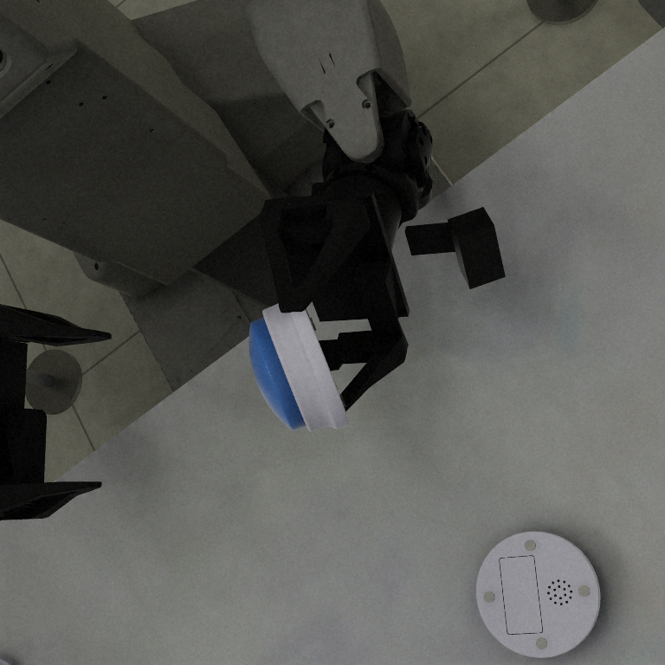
How far is the round button seen at (536, 590) from me, looking through this camera? (Unit: inches) Format: JSON
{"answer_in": 28.5}
Find out if the surface at (483, 644) is farther than 60 inches from the camera
Format: JSON
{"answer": false}
What's the front-to-back distance from the surface at (628, 365) to the surface at (507, 16), relative to the camera? (Unit: inches) Format: JSON
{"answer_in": 35.5}
What's the z-distance of the surface at (440, 165) from the camera? (Unit: inches) Format: JSON
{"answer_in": 65.6}
what is distance between the round button seen at (536, 590) and the surface at (354, 499)
(Unit: inches) Format: JSON
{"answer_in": 6.9}
Of the surface at (649, 510) and the surface at (128, 623), is the latter farther from the camera? Format: JSON
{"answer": true}
Distance from camera to the surface at (354, 499): does it exceed 16 inches? Format: JSON
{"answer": true}
